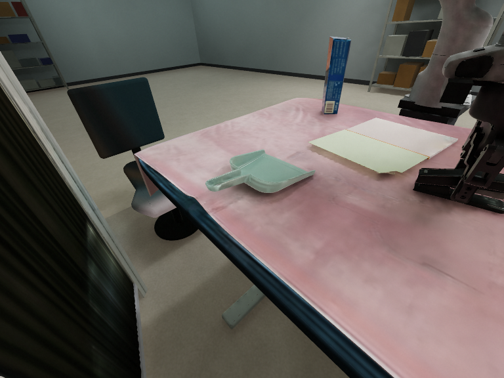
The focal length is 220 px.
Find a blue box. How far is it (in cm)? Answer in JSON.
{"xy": [338, 52], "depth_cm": 64.8}
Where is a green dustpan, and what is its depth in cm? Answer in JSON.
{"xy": [270, 180], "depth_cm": 44.3}
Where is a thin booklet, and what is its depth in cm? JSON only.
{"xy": [407, 142], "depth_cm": 54.0}
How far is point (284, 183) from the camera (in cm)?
39.9
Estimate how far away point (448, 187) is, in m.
0.368
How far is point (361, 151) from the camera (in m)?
0.505
